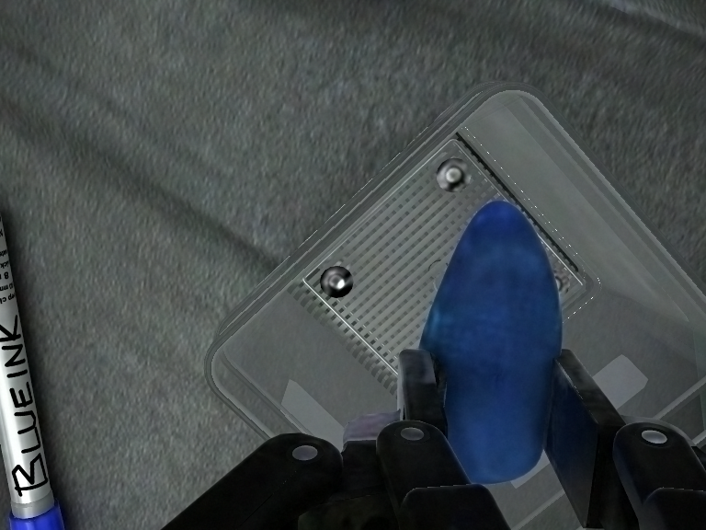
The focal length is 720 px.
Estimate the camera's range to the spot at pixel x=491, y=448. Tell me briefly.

Roughly 16.7cm from the viewpoint.

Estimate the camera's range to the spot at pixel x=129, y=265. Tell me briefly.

Roughly 26.2cm from the viewpoint.

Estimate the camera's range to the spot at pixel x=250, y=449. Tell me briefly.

Roughly 28.3cm from the viewpoint.

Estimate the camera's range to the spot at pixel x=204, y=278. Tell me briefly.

Roughly 26.3cm from the viewpoint.

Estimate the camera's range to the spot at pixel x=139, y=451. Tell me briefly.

Roughly 28.4cm from the viewpoint.

